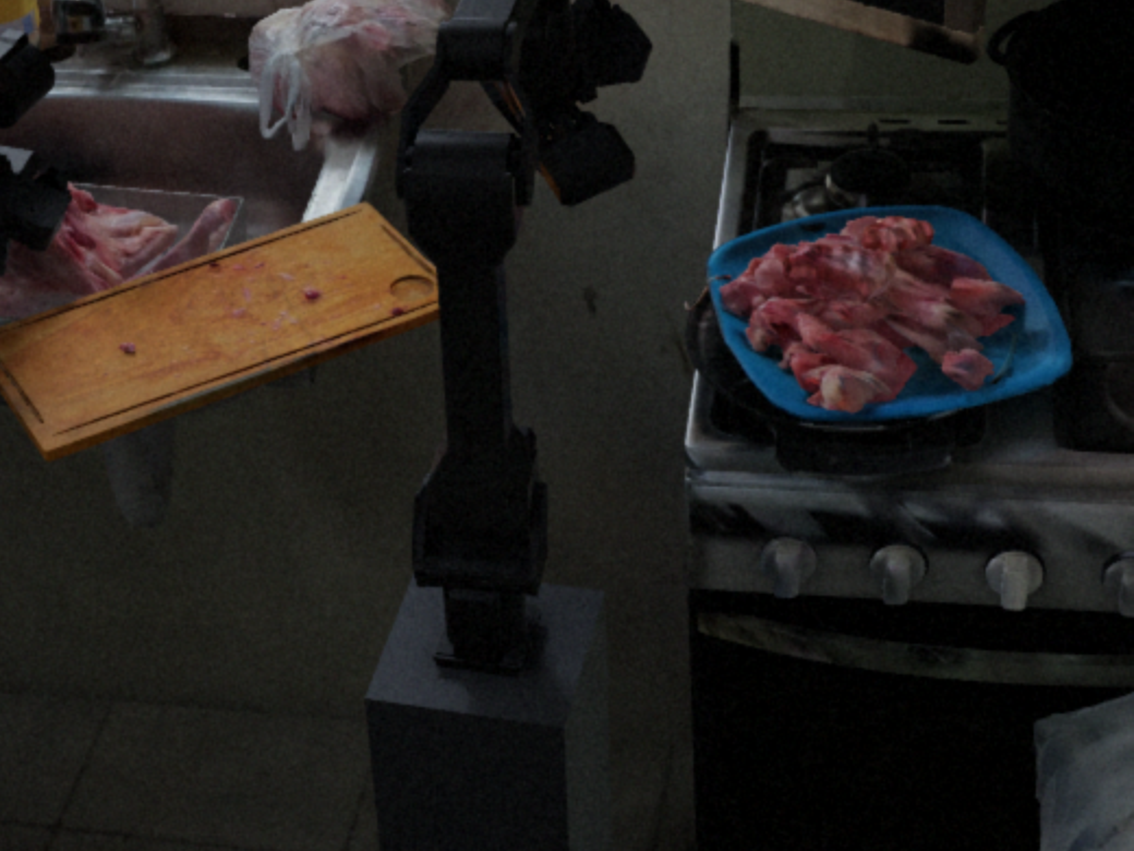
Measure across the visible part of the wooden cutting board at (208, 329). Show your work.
Actual size ≈ 37.6 cm
Edges: (6, 400), (422, 256)
Size in pixels = sqrt((422 - 6)^2 + (400 - 256)^2) = 440 px
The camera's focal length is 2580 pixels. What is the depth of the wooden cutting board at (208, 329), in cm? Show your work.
Distance from the camera = focal length * actual size / size in pixels = 2580 * 37.6 / 440 = 220.5 cm
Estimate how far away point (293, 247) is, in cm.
221.6
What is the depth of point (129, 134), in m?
2.51
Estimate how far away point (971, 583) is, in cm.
192.9
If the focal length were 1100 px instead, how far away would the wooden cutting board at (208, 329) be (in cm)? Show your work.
Distance from the camera = focal length * actual size / size in pixels = 1100 * 37.6 / 440 = 94.0 cm
